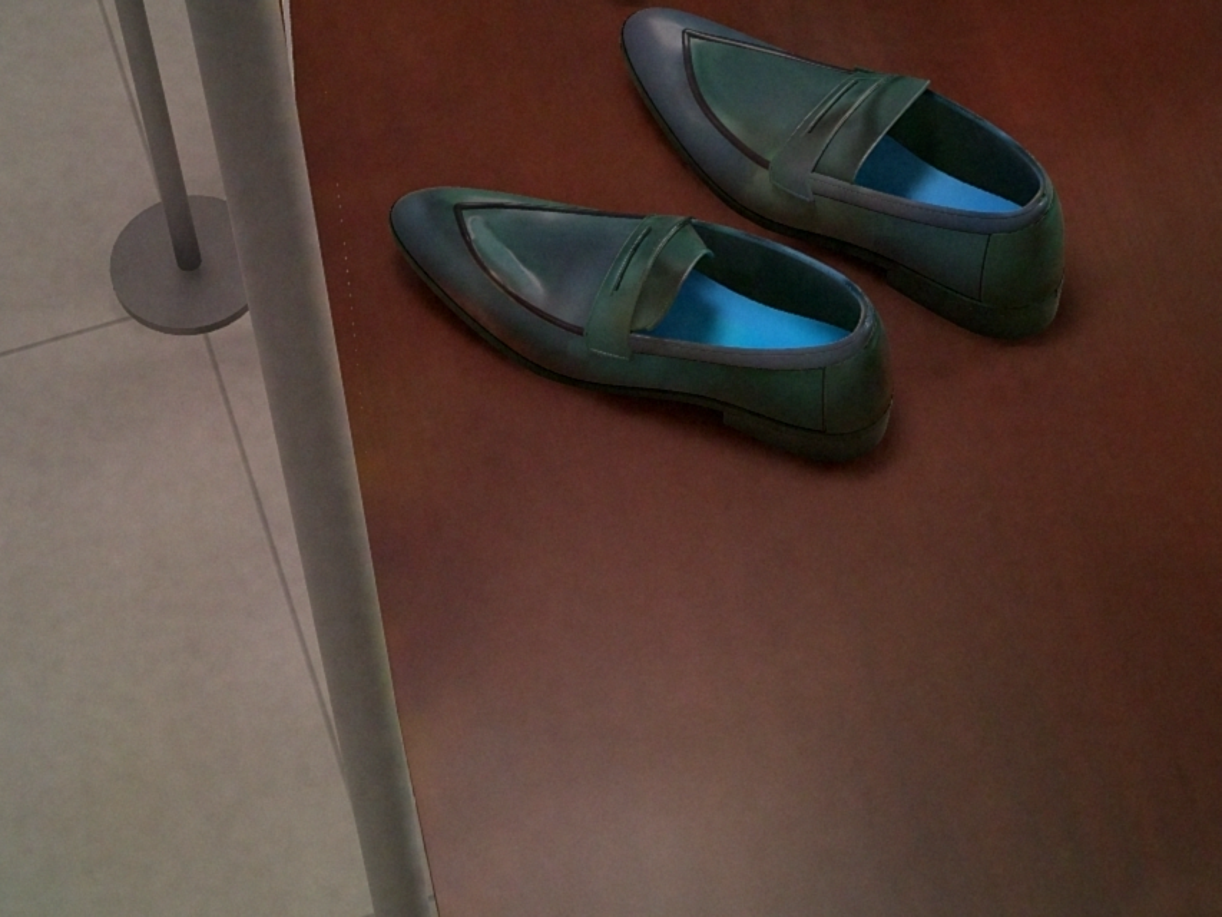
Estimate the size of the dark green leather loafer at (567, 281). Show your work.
Real span ≈ 30.8 cm
Opposite edges: (389, 228), (893, 380)
Span in the image = √((893 − 389)² + (380 − 228)²) = 526 px
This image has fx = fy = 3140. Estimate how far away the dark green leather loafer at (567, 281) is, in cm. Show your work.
Depth = focal length × real span / span in the image = 3140 × 30.8 / 526 = 183.9 cm
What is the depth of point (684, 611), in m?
1.735
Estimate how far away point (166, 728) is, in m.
2.534
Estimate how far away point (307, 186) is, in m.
0.812
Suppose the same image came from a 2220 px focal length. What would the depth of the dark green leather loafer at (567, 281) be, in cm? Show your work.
Depth = focal length × real span / span in the image = 2220 × 30.8 / 526 = 130.0 cm
